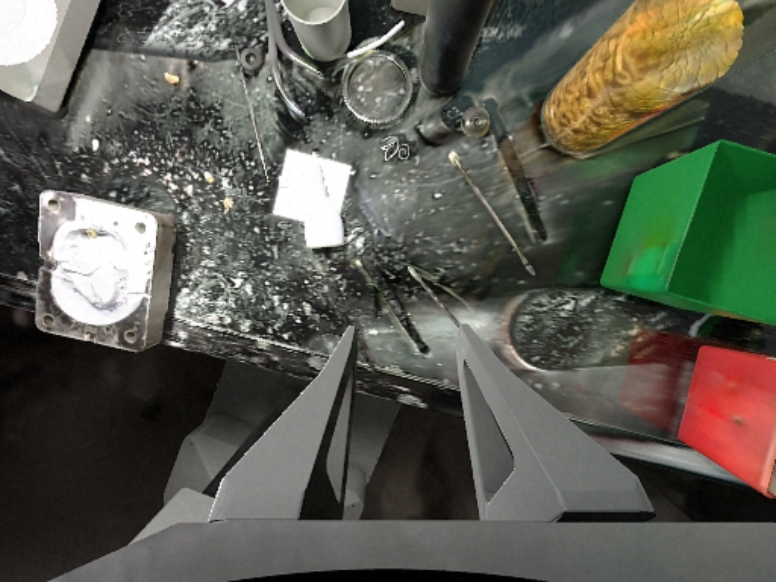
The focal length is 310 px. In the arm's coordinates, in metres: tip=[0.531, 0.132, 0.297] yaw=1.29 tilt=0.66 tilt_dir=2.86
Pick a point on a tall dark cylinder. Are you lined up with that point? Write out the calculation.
Tall dark cylinder: at (459, 29)
Spot straight below the gripper: (395, 293)
Offset right in the picture ≈ 0.048 m
Offset up in the picture ≈ 0.210 m
Picture right, in the arm's axes = (cos(yaw), sin(yaw)) = (cos(1.29), sin(1.29)) = (0.277, 0.961)
Picture up, in the arm's axes = (-sin(yaw), cos(yaw)) = (-0.961, 0.277)
Move = offset right * picture right + offset up * picture up = 0.048 * (0.277, 0.961) + 0.210 * (-0.961, 0.277) = (-0.189, 0.104) m
Goal = tip + move = (0.531, 0.132) + (-0.189, 0.104) = (0.342, 0.236) m
Length of the move = sqrt((-0.189)^2 + 0.104^2) = 0.216 m
Lined up (within 0.02 m)? 0.216 >= 0.02, so no
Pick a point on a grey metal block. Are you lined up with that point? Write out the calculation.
Grey metal block: at (105, 282)
Spot straight below the gripper: (395, 293)
Offset right in the picture ≈ -0.280 m
Offset up in the picture ≈ 0.015 m
Picture right, in the arm's axes = (cos(yaw), sin(yaw)) = (cos(1.29), sin(1.29)) = (0.277, 0.961)
Picture up, in the arm's axes = (-sin(yaw), cos(yaw)) = (-0.961, 0.277)
Move = offset right * picture right + offset up * picture up = -0.280 * (0.277, 0.961) + 0.015 * (-0.961, 0.277) = (-0.092, -0.265) m
Goal = tip + move = (0.531, 0.132) + (-0.092, -0.265) = (0.439, -0.133) m
Length of the move = sqrt((-0.092)^2 + (-0.265)^2) = 0.281 m
Lined up (within 0.02 m)? 0.281 >= 0.02, so no
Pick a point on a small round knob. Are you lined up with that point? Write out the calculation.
Small round knob: at (473, 125)
Spot straight below the gripper: (395, 293)
Offset right in the picture ≈ 0.081 m
Offset up in the picture ≈ 0.176 m
Picture right, in the arm's axes = (cos(yaw), sin(yaw)) = (cos(1.29), sin(1.29)) = (0.277, 0.961)
Picture up, in the arm's axes = (-sin(yaw), cos(yaw)) = (-0.961, 0.277)
Move = offset right * picture right + offset up * picture up = 0.081 * (0.277, 0.961) + 0.176 * (-0.961, 0.277) = (-0.147, 0.127) m
Goal = tip + move = (0.531, 0.132) + (-0.147, 0.127) = (0.384, 0.259) m
Length of the move = sqrt((-0.147)^2 + 0.127^2) = 0.194 m
Lined up (within 0.02 m)? 0.194 >= 0.02, so no
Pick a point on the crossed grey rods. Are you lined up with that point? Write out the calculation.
Crossed grey rods: at (278, 34)
Spot straight below the gripper: (395, 293)
Offset right in the picture ≈ -0.119 m
Offset up in the picture ≈ 0.264 m
Picture right, in the arm's axes = (cos(yaw), sin(yaw)) = (cos(1.29), sin(1.29)) = (0.277, 0.961)
Picture up, in the arm's axes = (-sin(yaw), cos(yaw)) = (-0.961, 0.277)
Move = offset right * picture right + offset up * picture up = -0.119 * (0.277, 0.961) + 0.264 * (-0.961, 0.277) = (-0.287, -0.041) m
Goal = tip + move = (0.531, 0.132) + (-0.287, -0.041) = (0.244, 0.091) m
Length of the move = sqrt((-0.287)^2 + (-0.041)^2) = 0.290 m
Lined up (within 0.02 m)? 0.290 >= 0.02, so no
